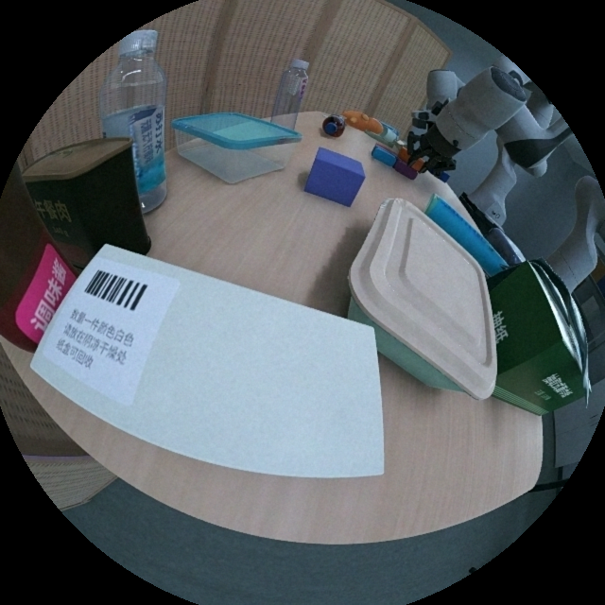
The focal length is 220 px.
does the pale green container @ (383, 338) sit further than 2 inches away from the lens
Yes.

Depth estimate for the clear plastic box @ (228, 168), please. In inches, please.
7.5

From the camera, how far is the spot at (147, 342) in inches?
2.2

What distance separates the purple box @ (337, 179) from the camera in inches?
8.7

